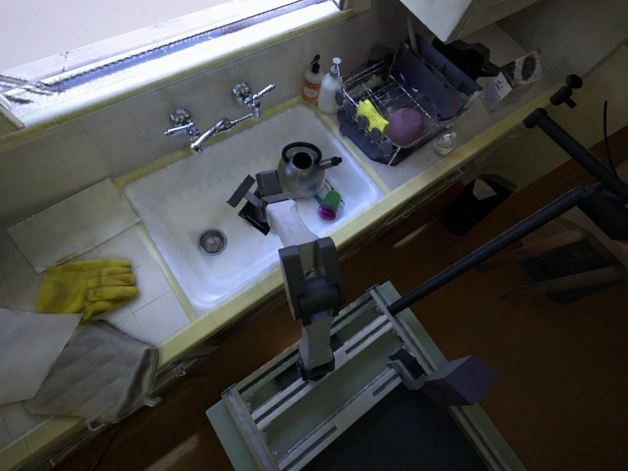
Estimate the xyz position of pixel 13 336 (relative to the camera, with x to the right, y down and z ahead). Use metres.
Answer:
(-0.727, 0.245, 0.708)

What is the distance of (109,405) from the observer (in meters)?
0.68

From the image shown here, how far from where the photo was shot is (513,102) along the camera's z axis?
4.162ft

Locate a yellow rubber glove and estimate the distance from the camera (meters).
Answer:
(73, 287), 0.749 meters

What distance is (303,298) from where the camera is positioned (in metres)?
0.47

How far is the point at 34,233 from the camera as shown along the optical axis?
799 millimetres

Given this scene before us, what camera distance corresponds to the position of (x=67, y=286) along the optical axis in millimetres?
749

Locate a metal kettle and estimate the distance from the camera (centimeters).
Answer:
[301,162], 120.8 centimeters

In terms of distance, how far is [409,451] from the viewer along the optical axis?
0.76 metres

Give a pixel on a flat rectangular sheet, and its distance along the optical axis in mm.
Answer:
(73, 235), 821 mm

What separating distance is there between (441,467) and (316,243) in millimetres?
719

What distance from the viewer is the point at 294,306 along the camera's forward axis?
1.520ft

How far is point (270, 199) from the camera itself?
64.8 cm

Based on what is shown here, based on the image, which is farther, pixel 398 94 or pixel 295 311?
pixel 398 94

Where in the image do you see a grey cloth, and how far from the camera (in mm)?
(107, 384), 694 mm

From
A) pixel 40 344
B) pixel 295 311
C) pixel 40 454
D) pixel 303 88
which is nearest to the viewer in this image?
pixel 295 311

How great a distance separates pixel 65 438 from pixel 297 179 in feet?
3.31

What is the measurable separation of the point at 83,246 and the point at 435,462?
3.638 feet

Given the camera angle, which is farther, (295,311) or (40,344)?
(40,344)

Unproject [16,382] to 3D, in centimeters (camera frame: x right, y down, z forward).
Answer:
(-69.6, 34.4, 68.6)

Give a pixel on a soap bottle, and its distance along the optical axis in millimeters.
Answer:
[311, 92], 1052 millimeters

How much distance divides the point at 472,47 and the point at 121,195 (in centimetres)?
128.6
